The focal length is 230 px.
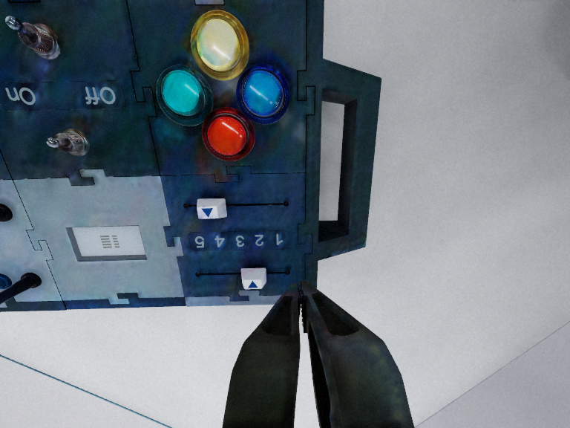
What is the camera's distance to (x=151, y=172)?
0.506 feet

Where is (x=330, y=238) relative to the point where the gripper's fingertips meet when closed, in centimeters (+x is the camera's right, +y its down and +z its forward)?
(2.7, -2.8, 3.2)

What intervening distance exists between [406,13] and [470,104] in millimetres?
105

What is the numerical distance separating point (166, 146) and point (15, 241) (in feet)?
0.461

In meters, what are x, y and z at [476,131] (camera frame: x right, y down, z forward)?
(0.194, -0.084, 0.229)

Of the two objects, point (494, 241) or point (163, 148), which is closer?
point (163, 148)

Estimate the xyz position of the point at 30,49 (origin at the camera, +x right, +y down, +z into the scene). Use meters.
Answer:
(-0.147, -0.095, 0.130)

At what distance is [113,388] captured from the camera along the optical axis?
0.336 meters

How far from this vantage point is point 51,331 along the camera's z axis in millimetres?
297

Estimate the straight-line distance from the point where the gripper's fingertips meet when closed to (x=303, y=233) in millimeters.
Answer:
44

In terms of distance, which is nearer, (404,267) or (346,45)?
(346,45)

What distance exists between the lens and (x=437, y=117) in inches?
8.80

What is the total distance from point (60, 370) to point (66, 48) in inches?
16.46

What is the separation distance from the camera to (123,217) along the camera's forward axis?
0.164 meters

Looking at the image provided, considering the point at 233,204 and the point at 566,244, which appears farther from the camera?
the point at 566,244

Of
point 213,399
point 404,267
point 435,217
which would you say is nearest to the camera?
point 435,217

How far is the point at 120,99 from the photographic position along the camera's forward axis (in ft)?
0.457

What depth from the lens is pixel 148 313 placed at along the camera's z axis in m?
0.292

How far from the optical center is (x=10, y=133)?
144 millimetres

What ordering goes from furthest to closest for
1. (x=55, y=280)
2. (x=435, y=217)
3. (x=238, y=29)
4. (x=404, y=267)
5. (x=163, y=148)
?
(x=404, y=267), (x=435, y=217), (x=55, y=280), (x=163, y=148), (x=238, y=29)

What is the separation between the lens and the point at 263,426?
6.2 centimetres

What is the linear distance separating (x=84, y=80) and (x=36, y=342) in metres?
0.370

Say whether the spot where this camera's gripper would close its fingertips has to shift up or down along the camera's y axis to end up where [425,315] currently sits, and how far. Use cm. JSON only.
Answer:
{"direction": "down", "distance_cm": 9.1}

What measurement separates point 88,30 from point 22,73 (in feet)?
0.163

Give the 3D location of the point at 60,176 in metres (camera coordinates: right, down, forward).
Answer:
(-0.153, -0.026, 0.154)

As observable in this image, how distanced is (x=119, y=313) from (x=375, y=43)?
417 mm

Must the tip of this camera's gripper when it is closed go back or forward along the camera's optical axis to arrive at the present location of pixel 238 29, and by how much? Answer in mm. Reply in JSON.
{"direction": "back", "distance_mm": 18}
